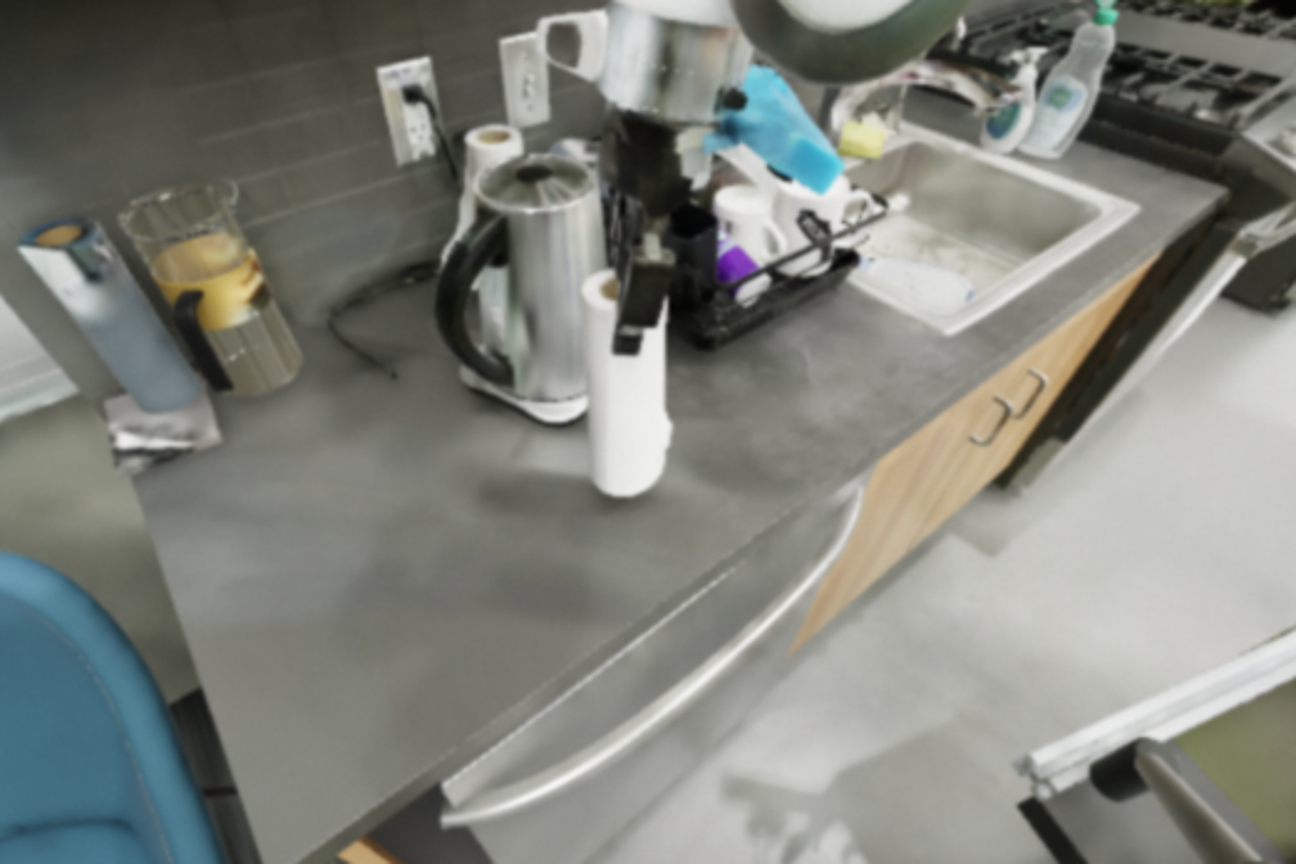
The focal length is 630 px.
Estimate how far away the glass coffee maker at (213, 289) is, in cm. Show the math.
True span ≈ 10.4 cm
Edges: (174, 312), (260, 264)
Span in pixels = √((260 − 174)² + (312 − 264)²) = 98 px
Depth = focal length × true span / span in pixels = 630 × 10.4 / 98 = 66.9 cm
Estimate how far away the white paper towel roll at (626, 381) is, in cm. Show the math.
True span ≈ 6.4 cm
Edges: (586, 383), (662, 381)
Span in pixels = √((662 − 586)² + (383 − 381)²) = 76 px
Depth = focal length × true span / span in pixels = 630 × 6.4 / 76 = 53.1 cm
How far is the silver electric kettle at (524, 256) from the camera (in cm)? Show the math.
True span ≈ 23.9 cm
Edges: (501, 389), (543, 154)
Span in pixels = √((543 − 501)² + (389 − 154)²) = 239 px
Depth = focal length × true span / span in pixels = 630 × 23.9 / 239 = 63.0 cm
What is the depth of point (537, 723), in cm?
54.1
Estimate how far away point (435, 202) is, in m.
0.866
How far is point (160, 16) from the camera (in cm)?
58.7
